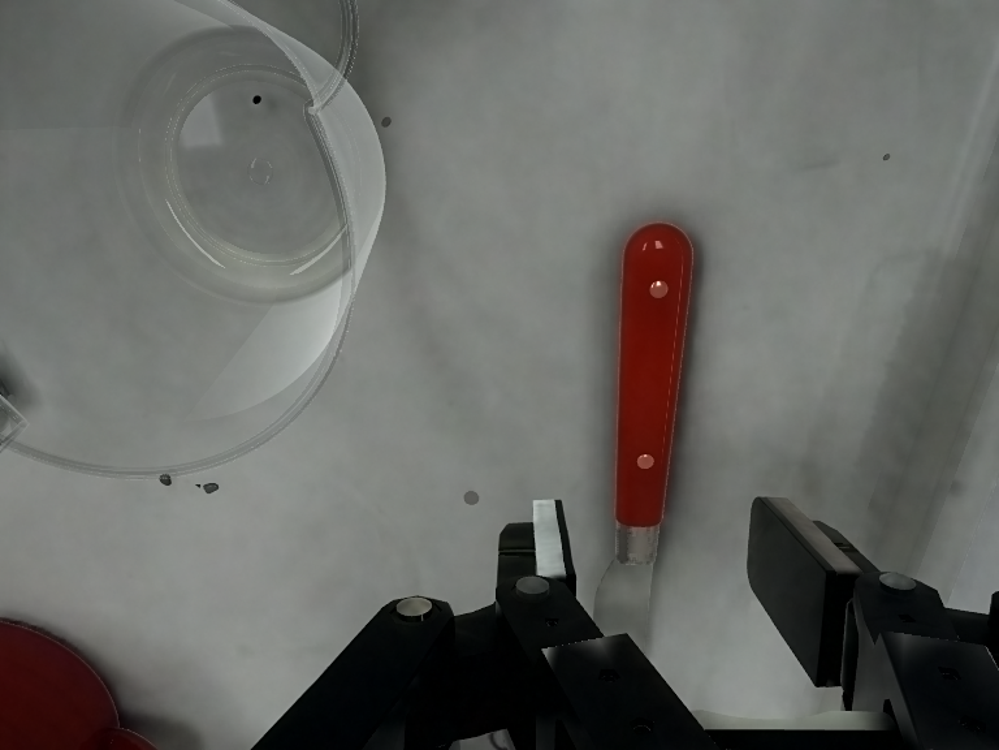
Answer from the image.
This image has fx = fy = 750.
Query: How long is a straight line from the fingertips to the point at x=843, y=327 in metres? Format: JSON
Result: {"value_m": 0.086}
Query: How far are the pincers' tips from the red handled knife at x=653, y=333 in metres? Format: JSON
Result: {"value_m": 0.055}
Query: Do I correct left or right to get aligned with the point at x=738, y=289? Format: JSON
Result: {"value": "right"}
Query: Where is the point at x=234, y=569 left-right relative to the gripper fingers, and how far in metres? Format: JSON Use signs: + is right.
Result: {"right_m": -0.118}
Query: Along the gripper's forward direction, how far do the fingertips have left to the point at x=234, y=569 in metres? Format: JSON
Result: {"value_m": 0.062}
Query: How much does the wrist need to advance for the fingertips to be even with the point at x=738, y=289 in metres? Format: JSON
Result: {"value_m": 0.047}
